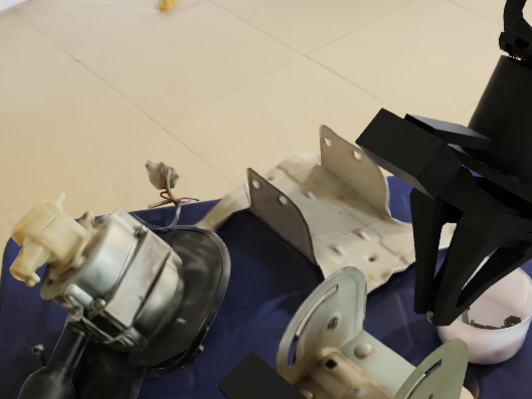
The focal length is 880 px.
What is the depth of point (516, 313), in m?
0.62
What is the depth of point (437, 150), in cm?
41.3
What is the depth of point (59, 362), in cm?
57.6
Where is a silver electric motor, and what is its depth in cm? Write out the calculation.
Position in the image: (145, 303)
Endpoints: (36, 204), (140, 387)
Size in the image = sqrt((140 - 36)^2 + (387 - 204)^2) = 210 px
Real size: about 14.3 cm
Distance = focal length * real size / size in the image = 880 * 14.3 / 210 = 59.9 cm
